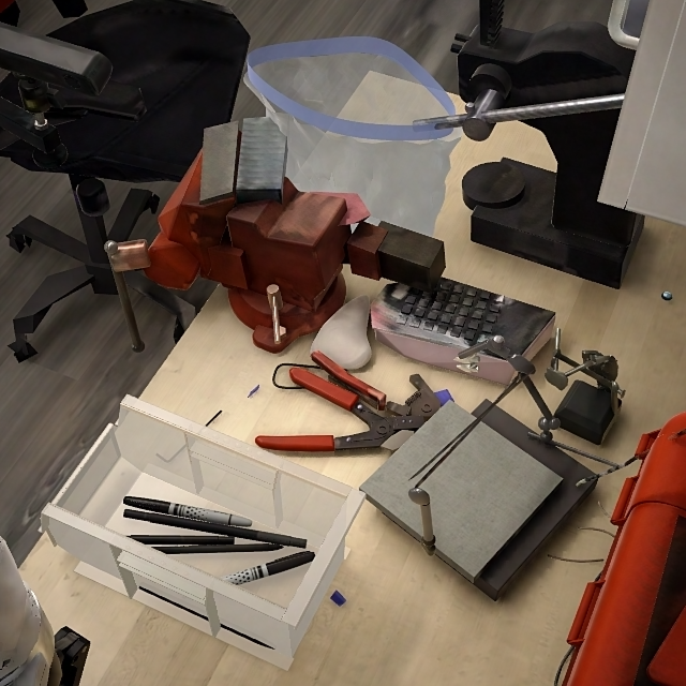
Estimate the camera's range to the red bench vise at 281,271.
A. 83.3 in
B. 47.3 in
B
Depth reading at the translucent storage box at 145,460?
A. 20.7 in
B. 43.4 in
B
Measure how far the red bench vise at 281,271 and the crimping pliers at 426,397 are from each other.
A. 4.9 in
B. 8.5 in
B
Which one is more in the foreground, the surface at 76,354 or the black pen at 226,540?
A. the black pen at 226,540
B. the surface at 76,354
A
Looking at this photo, what's the depth of the crimping pliers at 426,397?
A. 24.5 in
B. 46.5 in
B
